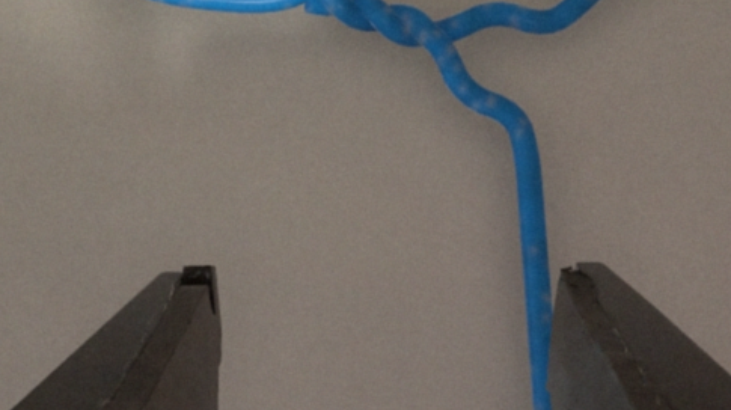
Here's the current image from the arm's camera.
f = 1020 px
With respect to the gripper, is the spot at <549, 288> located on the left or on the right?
right
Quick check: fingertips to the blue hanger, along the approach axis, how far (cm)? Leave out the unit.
7.7
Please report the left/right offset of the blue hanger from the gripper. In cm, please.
right: 1.4
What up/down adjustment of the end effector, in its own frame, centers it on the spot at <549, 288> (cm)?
down: 3.8
